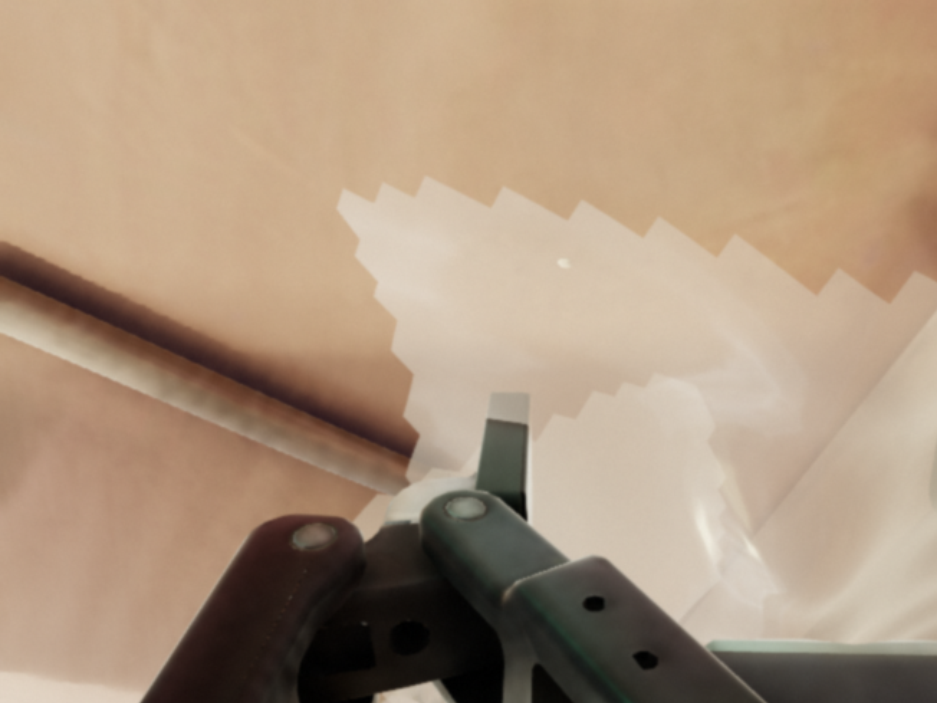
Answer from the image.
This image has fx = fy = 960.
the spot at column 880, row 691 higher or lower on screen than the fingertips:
lower
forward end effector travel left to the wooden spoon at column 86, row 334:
0.058 m
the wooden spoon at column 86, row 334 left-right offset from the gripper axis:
left: 0.140 m
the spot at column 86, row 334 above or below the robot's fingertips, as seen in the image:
above
